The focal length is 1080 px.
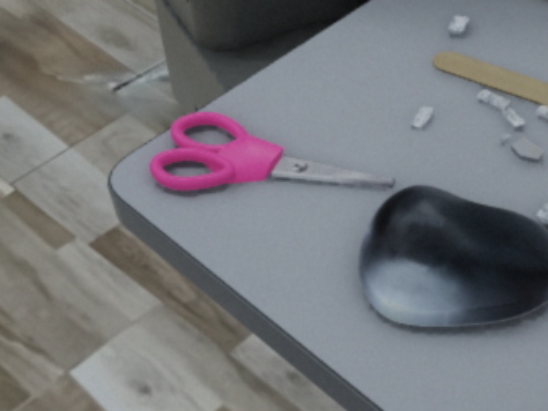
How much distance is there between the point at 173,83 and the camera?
152.1 cm

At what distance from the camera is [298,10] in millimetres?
1309

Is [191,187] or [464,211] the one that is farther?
[191,187]

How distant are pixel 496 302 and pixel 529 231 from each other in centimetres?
4.5

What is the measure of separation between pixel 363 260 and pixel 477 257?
59mm

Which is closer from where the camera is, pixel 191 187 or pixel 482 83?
pixel 191 187

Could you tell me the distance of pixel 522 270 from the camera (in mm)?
525

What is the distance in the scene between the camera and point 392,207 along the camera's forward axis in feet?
1.80

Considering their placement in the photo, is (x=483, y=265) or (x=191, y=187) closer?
(x=483, y=265)

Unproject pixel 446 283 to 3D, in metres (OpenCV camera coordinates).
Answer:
(0.084, 0.038, 0.523)

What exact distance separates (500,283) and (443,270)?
0.03m

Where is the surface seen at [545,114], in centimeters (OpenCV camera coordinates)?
(16.1, -5.4, 62.9)

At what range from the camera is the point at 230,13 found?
4.166 feet

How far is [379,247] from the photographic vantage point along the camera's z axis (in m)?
0.54

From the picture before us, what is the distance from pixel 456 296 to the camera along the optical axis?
1.714 feet

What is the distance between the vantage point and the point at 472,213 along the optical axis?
53.9 cm

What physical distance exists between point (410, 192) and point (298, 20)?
80.0cm
